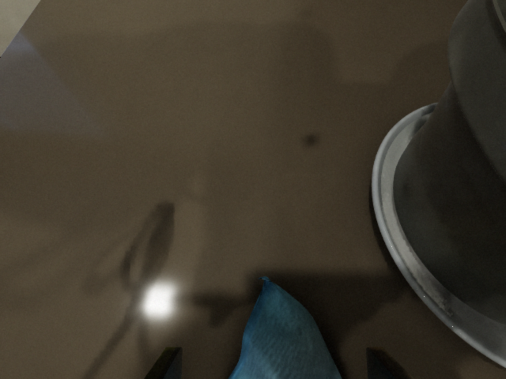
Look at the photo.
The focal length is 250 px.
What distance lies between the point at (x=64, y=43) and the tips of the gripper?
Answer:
Something like 33.5 cm.
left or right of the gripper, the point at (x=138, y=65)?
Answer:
Left.
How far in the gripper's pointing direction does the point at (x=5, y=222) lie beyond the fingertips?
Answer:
Still 4.2 cm.
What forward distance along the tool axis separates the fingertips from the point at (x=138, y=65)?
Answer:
I'd say 9.4 cm.
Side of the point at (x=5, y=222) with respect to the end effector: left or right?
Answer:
It's left for the point at (x=5, y=222).
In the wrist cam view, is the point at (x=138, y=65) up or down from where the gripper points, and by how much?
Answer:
21.9 cm up in the wrist view.
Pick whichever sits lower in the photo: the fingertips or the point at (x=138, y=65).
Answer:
The fingertips are lower in the photo.
